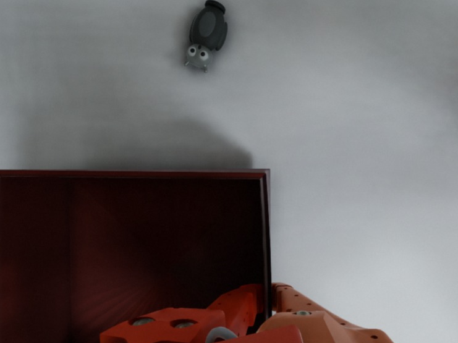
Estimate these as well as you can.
Operator: What's the approach-axis offset to the grey figurine seen at (x=208, y=23) from the fingertips? Give it in millimetres.
Robot: 35 millimetres
Operator: If I want the fingers aimed exactly at the grey figurine seen at (x=208, y=23), how do I shift them without going forward? Give it in millimetres.
Robot: 22 millimetres left; 149 millimetres up
